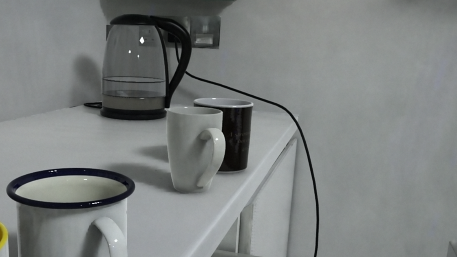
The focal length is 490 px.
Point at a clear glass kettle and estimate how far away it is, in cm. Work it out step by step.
Position in the image: (125, 61)
Edges: (142, 109), (151, 15)
Apparent size = sqrt((151 - 142)^2 + (109 - 15)^2) = 94 px
Physical size ≈ 22.1 cm
Depth = focal length * physical size / apparent size = 490 * 22.1 / 94 = 115.2 cm
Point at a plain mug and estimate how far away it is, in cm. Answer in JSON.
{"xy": [195, 157], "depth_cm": 59.4}
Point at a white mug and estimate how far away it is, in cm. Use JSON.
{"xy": [56, 249], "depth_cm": 33.0}
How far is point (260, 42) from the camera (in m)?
1.30
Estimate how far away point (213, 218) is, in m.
0.53
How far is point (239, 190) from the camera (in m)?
0.64
